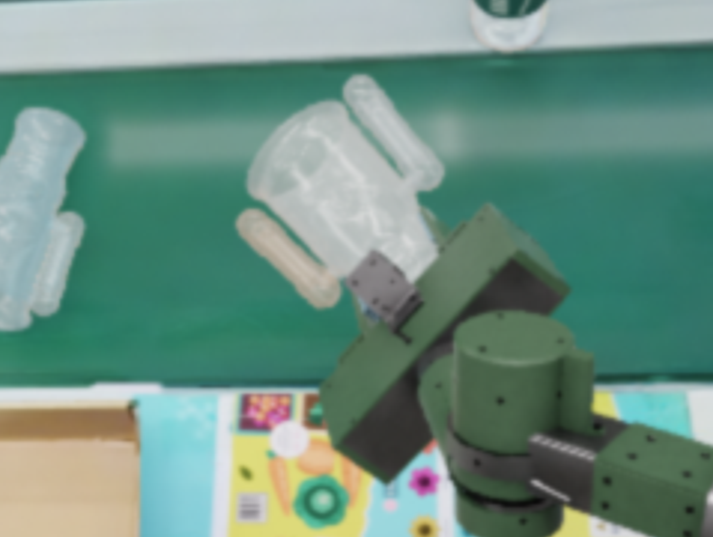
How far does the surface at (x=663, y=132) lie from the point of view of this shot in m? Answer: Roughly 1.2 meters from the viewpoint.
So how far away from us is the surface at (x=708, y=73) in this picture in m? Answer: Maybe 1.3 meters.
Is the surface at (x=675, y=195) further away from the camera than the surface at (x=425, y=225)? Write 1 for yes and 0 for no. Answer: 1
